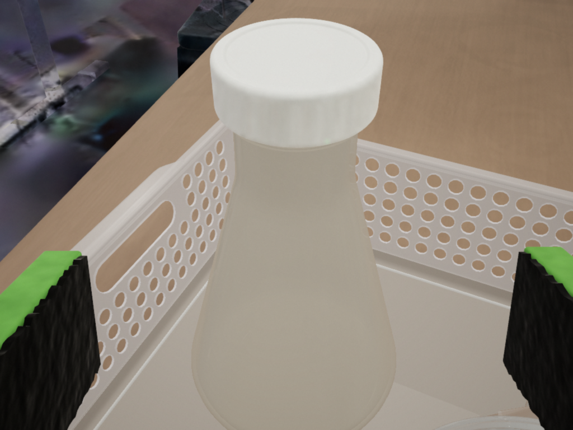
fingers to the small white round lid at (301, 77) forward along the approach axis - 74 mm
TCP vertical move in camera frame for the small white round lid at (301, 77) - up
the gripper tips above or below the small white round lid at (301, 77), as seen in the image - below
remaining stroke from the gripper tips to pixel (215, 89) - 82 mm
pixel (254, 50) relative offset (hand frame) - left by 13 mm, up by 38 mm, forward by 91 mm
